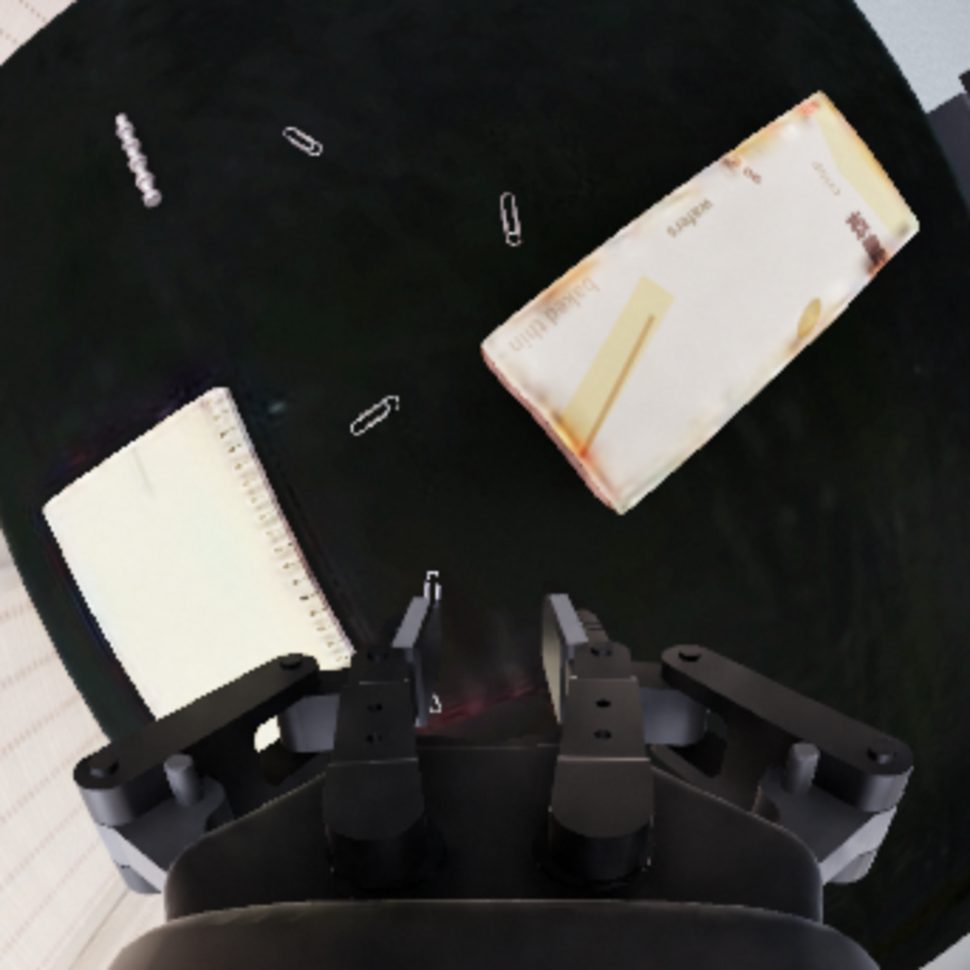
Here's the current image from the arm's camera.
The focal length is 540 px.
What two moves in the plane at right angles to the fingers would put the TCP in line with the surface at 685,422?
3.1 inches to the right and 2.3 inches up
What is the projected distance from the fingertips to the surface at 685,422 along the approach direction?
2.6 inches
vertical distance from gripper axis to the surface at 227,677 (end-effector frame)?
3.2 inches down
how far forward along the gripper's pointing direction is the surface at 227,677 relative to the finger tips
4.1 inches
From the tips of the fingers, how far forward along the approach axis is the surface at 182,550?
4.1 inches
